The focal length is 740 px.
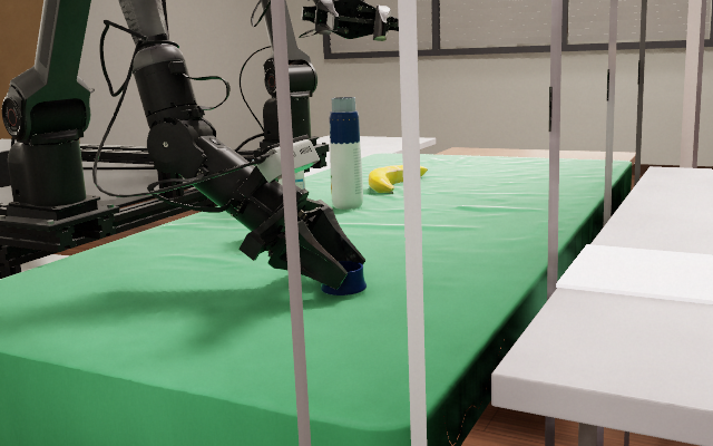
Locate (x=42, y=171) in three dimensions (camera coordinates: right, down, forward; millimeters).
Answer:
(-411, -68, 971)

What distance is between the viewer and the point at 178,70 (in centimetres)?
78.0

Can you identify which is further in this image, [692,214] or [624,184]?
[624,184]

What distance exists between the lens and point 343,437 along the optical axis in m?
0.49

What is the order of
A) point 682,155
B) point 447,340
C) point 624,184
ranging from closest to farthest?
point 447,340 → point 624,184 → point 682,155

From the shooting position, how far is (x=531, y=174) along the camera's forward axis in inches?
54.49

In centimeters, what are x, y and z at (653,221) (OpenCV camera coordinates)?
(40.2, -0.2, 100.3)

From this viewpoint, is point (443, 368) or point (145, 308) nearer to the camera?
point (443, 368)

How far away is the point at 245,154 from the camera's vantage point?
1.64m

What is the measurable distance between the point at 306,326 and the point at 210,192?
19.5 centimetres

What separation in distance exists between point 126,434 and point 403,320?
25.6cm

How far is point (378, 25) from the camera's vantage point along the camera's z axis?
3.911 feet

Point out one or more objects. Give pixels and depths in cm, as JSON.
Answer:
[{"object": "thin white board", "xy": [655, 275], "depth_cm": 76.3}, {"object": "yellow banana", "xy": [382, 181], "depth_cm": 125.5}]

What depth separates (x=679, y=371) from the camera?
55.4 cm

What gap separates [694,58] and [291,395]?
1.70 m

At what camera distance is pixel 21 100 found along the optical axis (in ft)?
3.04

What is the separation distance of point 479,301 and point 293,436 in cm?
27.3

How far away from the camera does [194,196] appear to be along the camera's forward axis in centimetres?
134.6
